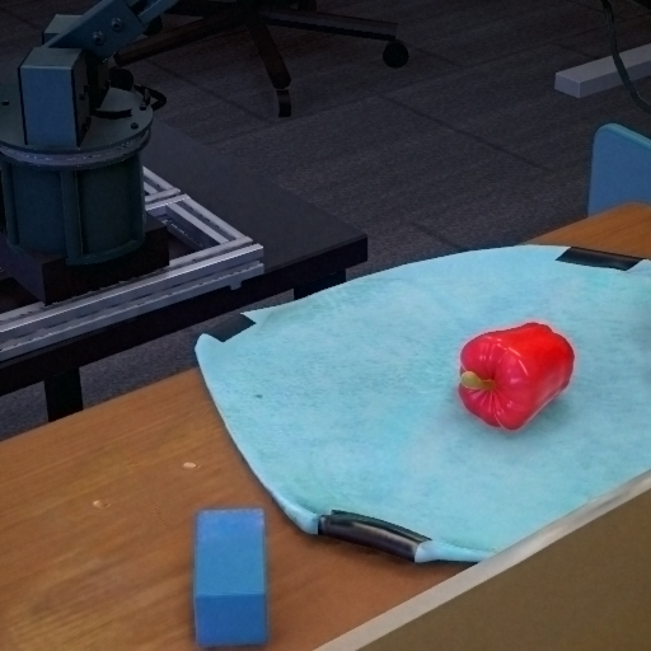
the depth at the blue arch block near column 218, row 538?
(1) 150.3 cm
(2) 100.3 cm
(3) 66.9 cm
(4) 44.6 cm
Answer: 3
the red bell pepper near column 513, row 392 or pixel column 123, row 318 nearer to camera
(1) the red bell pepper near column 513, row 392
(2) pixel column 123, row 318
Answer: 1
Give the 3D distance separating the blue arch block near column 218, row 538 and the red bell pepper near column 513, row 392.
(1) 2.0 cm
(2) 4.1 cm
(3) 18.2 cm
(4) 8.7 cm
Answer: 3
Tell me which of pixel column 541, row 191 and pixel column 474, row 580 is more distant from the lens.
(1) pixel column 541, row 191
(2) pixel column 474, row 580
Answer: 1
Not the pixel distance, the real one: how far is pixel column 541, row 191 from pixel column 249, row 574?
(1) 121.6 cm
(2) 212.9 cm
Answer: 2
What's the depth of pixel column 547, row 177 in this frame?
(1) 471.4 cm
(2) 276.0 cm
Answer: 2
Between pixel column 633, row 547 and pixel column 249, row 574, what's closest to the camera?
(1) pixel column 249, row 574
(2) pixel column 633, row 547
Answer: 2
